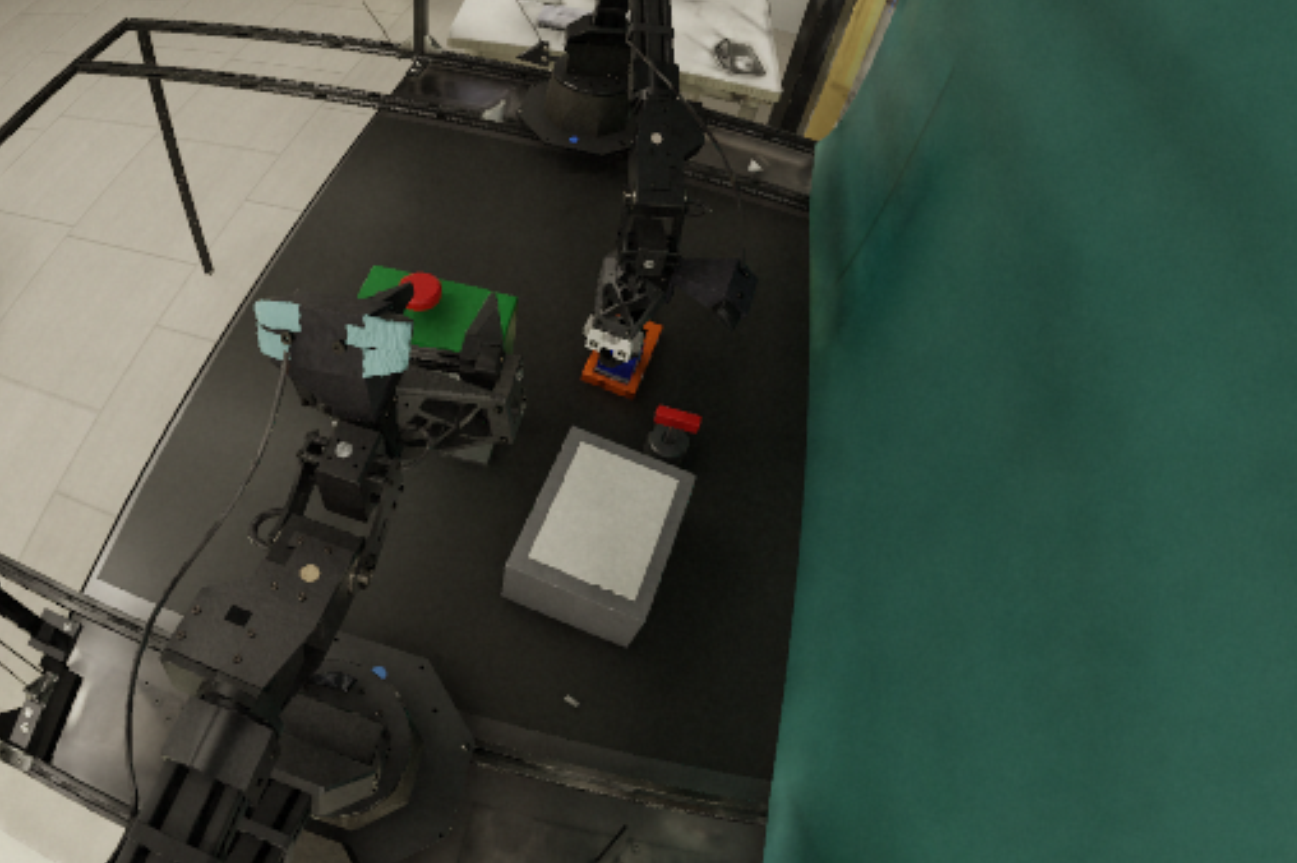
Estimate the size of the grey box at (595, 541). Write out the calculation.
Physical size ≈ 17.6 cm
Edge pixels: (563, 622), (632, 449)
Size in the image = √((632 - 563)² + (622 - 449)²) = 186 px
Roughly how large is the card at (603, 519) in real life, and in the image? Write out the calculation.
Physical size ≈ 10.1 cm
Edge pixels: (554, 499), (657, 541)
Size in the image = √((657 - 554)² + (541 - 499)²) = 111 px
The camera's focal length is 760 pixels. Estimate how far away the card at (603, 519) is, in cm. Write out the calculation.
Distance = focal length × physical size / size in the image = 760 × 10.1 / 111 = 69.2 cm
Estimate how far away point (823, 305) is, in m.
0.939
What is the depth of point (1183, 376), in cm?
29.1
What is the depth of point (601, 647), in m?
0.693
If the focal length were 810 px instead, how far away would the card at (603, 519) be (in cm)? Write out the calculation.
Distance = focal length × physical size / size in the image = 810 × 10.1 / 111 = 73.7 cm
